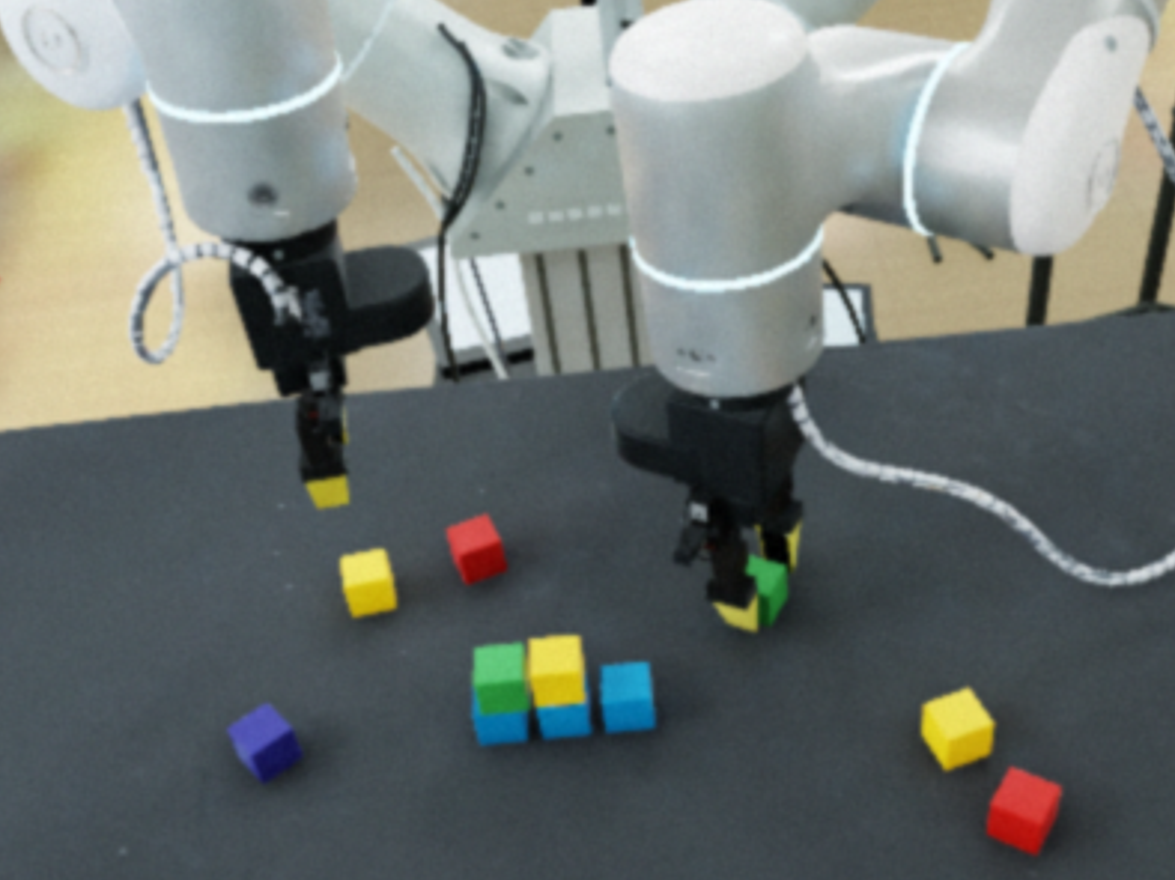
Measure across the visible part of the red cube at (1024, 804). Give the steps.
Real span ≈ 4.1 cm
Edge pixels: (1009, 843), (1037, 776)
Span in pixels = sqrt((1037 - 1009)^2 + (843 - 776)^2) = 73 px
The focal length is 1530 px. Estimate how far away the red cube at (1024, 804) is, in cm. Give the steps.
Distance from the camera = focal length * real span / span in pixels = 1530 * 4.1 / 73 = 85.9 cm
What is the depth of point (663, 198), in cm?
75.8
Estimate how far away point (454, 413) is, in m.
1.182
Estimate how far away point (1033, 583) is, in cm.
100.1
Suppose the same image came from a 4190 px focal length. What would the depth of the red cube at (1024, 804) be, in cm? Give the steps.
Distance from the camera = focal length * real span / span in pixels = 4190 * 4.1 / 73 = 235.3 cm
